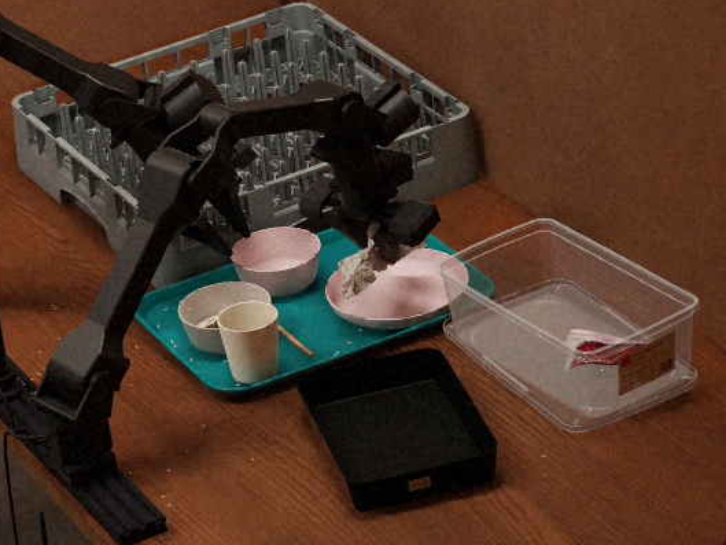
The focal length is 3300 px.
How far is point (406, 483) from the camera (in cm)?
381.7
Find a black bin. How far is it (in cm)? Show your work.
Pixel: (408, 444)
Opposite edges: (322, 446), (477, 409)
Apparent size = sqrt((477 - 322)^2 + (446 - 409)^2) = 159 px
Actual size: about 19.4 cm
Depth = focal length * actual size / apparent size = 3300 * 19.4 / 159 = 402.6 cm
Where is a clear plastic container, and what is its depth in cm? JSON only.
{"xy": [574, 422], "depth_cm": 393.0}
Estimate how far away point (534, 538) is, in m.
3.737
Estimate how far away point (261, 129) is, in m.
3.963
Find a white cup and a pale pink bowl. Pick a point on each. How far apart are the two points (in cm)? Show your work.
White cup: pixel (244, 349), depth: about 407.0 cm
Pale pink bowl: pixel (254, 261), depth: about 436.1 cm
Difference in the image plane: about 10.6 cm
Depth difference = 436.1 - 407.0 = 29.1 cm
Distance = sqrt(difference in the image plane^2 + depth difference^2) = sqrt(10.6^2 + 29.1^2) = 31.0 cm
